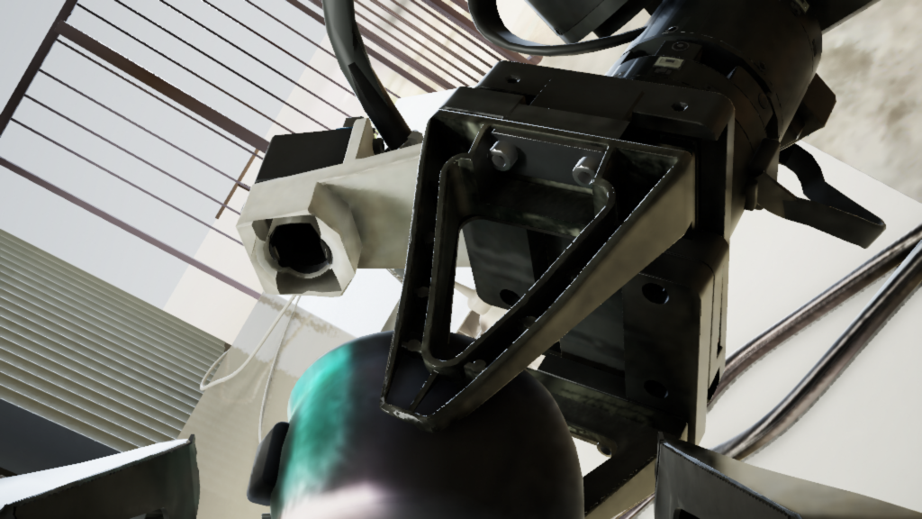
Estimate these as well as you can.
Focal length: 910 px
(1) To get my fingers lined up with point (889, 226), which way and how far do I move sideways?
Solution: 0.209 m right
(2) To get my fingers lined up with point (282, 173), which way and how far do I move sideways?
Solution: 0.047 m left
(3) To get my fingers lined up with point (849, 377), which way and how far do I move sideways?
Solution: 0.179 m right
(4) Give the along-axis distance from the fingertip plane to point (849, 377).
Solution: 0.204 m
(5) Robot self-check: advance 0.13 m in gripper direction; still short of point (889, 226)?
Solution: yes
